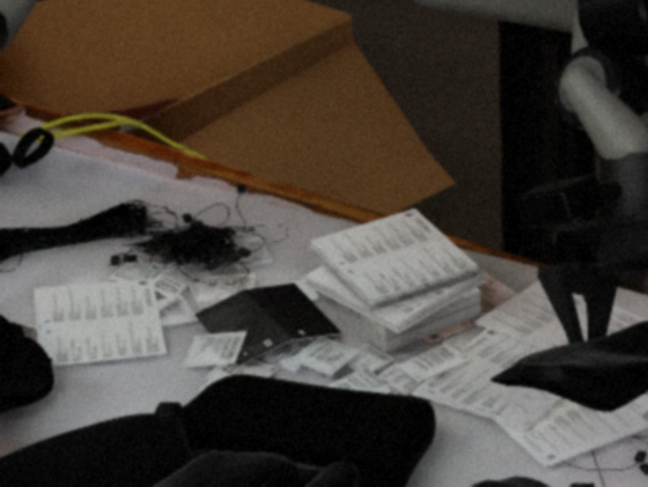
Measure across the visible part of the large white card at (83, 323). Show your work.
Physical span ≈ 9.1 cm
Endpoints: (37, 327), (159, 317)
Span in pixels = sqrt((159 - 37)^2 + (327 - 317)^2) = 122 px
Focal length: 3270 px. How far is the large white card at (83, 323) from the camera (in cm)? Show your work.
Depth = focal length * physical span / span in pixels = 3270 * 9.1 / 122 = 243.9 cm
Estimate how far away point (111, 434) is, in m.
2.166
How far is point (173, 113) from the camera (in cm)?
312.0
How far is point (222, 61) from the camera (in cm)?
341.4
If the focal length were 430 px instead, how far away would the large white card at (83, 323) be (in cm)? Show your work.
Depth = focal length * physical span / span in pixels = 430 * 9.1 / 122 = 32.1 cm
